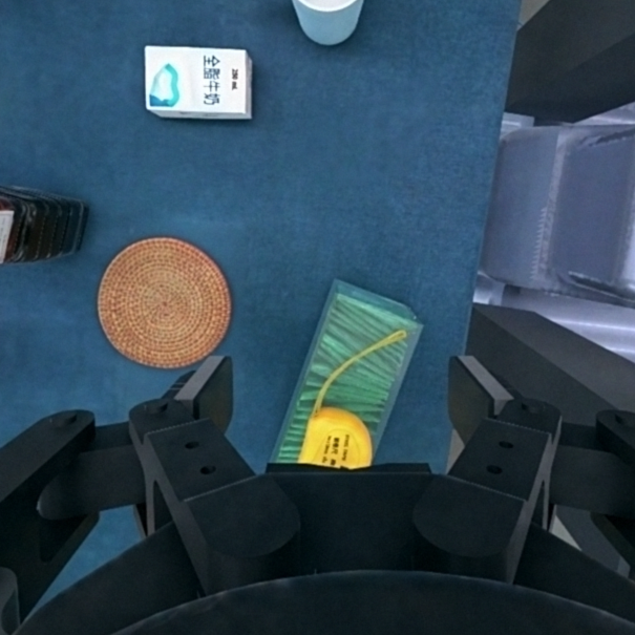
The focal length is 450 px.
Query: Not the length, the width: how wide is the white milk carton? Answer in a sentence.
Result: The breadth of the white milk carton is about 70 millimetres.
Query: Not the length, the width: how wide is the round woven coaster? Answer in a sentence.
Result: The breadth of the round woven coaster is about 158 millimetres.
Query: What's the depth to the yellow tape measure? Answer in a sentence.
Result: Relative to the camera, the yellow tape measure sits at a depth of 419 millimetres.
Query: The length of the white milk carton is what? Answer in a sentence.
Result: The estimate for the length of the white milk carton is 108 millimetres.
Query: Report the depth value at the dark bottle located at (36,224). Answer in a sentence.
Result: From the lens, the dark bottle located at (36,224) is about 436 millimetres away.
